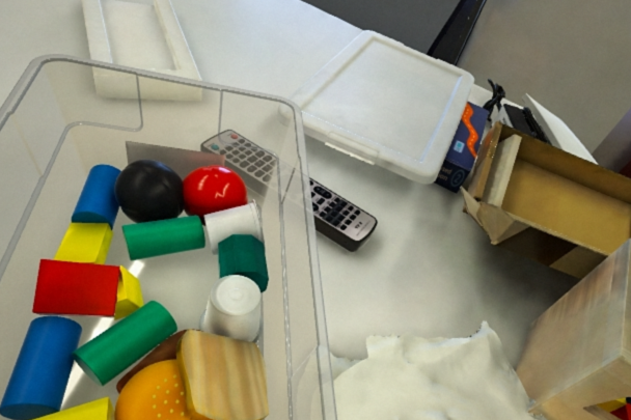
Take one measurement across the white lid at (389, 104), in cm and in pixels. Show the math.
Physical span ≈ 20.3 cm
Edge pixels: (315, 73), (455, 133)
Span in the image = √((455 − 315)² + (133 − 73)²) = 152 px
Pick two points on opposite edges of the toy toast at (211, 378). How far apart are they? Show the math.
Physical span ≈ 6.3 cm
Edge pixels: (181, 380), (266, 375)
Span in the image = √((266 − 181)² + (380 − 375)²) = 85 px
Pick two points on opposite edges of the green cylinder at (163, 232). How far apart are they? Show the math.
Physical span ≈ 3.0 cm
Edge pixels: (161, 219), (167, 255)
Span in the image = √((167 − 161)² + (255 − 219)²) = 36 px
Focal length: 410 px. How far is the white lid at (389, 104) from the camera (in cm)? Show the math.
Distance = focal length × physical span ÷ span in the image = 410 × 20.3 ÷ 152 = 54.8 cm
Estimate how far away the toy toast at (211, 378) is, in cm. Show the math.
Distance = focal length × physical span ÷ span in the image = 410 × 6.3 ÷ 85 = 30.4 cm
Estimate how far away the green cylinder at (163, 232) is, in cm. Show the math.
Distance = focal length × physical span ÷ span in the image = 410 × 3.0 ÷ 36 = 34.2 cm
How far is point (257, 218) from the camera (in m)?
0.360
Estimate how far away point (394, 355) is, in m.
0.320
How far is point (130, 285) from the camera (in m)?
0.305
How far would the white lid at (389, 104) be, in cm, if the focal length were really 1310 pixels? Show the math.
Distance = focal length × physical span ÷ span in the image = 1310 × 20.3 ÷ 152 = 175.0 cm
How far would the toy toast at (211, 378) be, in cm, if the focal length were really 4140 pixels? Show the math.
Distance = focal length × physical span ÷ span in the image = 4140 × 6.3 ÷ 85 = 306.8 cm
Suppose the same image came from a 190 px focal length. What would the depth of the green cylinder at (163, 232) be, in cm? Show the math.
Distance = focal length × physical span ÷ span in the image = 190 × 3.0 ÷ 36 = 15.8 cm
